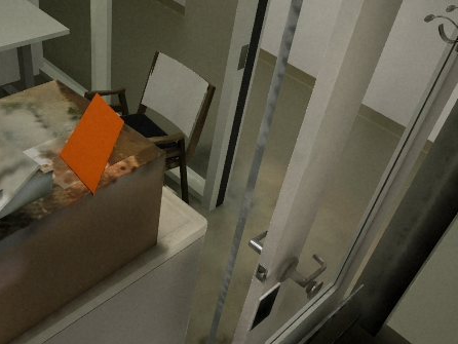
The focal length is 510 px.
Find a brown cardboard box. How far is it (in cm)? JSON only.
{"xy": [34, 157], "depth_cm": 54.9}
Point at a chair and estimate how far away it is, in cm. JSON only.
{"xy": [184, 83], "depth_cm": 271.4}
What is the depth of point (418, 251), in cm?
210.9
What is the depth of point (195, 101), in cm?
265.1
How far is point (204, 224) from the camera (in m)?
0.725
